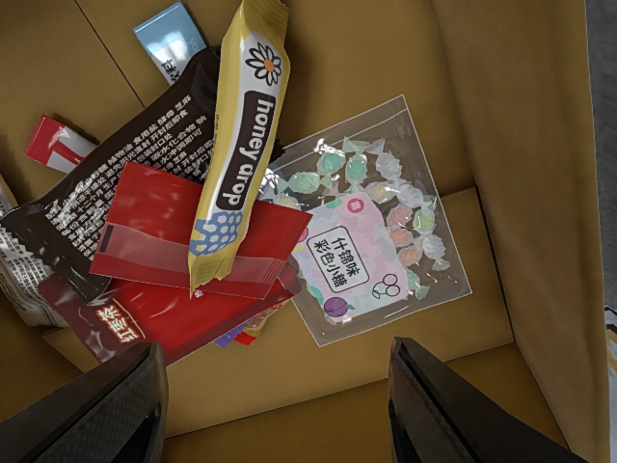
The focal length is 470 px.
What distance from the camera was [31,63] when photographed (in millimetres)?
197

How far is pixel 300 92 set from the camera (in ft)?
0.671

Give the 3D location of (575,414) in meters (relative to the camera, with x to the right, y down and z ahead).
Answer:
(0.115, 0.079, 0.205)

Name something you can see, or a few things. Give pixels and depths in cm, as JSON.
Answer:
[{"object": "light blue stick sachet", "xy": [178, 38], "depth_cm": 18.8}, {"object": "yellow candy pack", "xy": [254, 42], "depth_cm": 16.1}, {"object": "red stick sachet", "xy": [59, 155], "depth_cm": 21.1}]

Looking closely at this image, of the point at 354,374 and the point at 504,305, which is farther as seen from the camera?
the point at 354,374

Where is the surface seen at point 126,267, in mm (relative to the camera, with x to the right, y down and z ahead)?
(-77, 15, 201)

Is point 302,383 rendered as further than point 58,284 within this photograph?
Yes

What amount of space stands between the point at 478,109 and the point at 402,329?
0.501 feet

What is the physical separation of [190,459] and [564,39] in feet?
1.069

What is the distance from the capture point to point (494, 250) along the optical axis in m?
0.251

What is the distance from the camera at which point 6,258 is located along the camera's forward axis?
23.0 centimetres

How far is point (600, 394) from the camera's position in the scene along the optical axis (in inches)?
6.55

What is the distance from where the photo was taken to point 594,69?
22.2 cm

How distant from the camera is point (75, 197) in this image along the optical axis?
0.187 m

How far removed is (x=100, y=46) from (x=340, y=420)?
9.76 inches

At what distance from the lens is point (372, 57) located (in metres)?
0.196

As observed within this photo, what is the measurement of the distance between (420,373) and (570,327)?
11.8 centimetres

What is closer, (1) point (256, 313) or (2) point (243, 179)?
(2) point (243, 179)
